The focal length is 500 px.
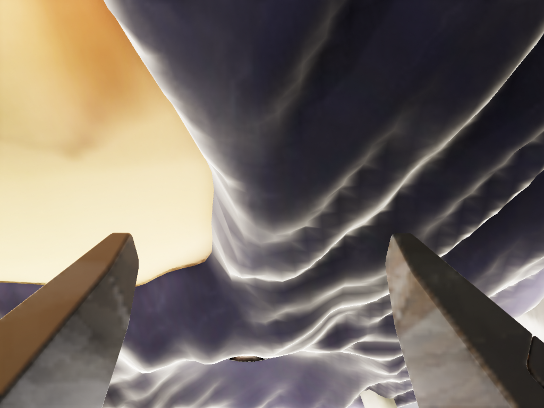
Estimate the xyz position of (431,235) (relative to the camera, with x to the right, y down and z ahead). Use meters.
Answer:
(0.043, 0.008, 0.135)

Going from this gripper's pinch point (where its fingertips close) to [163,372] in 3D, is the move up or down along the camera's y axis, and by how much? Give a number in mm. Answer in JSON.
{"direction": "down", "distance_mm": 79}

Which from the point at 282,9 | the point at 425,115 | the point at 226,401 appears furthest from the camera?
the point at 226,401

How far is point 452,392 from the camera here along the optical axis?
7.8 cm

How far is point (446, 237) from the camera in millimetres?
135

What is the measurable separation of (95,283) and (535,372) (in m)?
0.068

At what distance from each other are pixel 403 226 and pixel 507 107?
0.144ft

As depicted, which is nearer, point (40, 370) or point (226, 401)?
point (40, 370)

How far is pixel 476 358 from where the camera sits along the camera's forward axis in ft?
0.226

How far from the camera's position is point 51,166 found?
0.426ft

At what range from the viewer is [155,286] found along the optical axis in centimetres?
19.1

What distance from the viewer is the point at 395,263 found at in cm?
10.2

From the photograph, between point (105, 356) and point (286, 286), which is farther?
point (286, 286)

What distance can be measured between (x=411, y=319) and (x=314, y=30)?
5.5cm

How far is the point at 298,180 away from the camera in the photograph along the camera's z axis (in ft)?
0.339

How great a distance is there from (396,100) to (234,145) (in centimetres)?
3.3

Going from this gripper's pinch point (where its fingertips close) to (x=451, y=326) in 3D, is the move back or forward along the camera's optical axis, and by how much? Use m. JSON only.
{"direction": "back", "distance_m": 0.032}

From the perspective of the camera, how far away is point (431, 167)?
111 mm

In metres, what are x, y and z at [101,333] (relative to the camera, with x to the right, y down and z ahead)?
(-0.031, 0.023, 0.090)

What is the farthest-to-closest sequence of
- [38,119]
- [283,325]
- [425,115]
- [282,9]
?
[283,325]
[38,119]
[425,115]
[282,9]

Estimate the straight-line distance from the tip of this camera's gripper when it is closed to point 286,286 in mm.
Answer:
55

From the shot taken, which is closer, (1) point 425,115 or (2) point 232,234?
(1) point 425,115

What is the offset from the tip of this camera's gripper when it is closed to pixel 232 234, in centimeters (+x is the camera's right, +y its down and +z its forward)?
(-0.9, 0.0, 3.4)

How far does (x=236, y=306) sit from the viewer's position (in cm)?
18.1

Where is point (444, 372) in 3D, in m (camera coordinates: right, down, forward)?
(0.028, 0.027, 0.080)

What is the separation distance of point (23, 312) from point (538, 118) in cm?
9.7

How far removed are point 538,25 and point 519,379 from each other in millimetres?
48
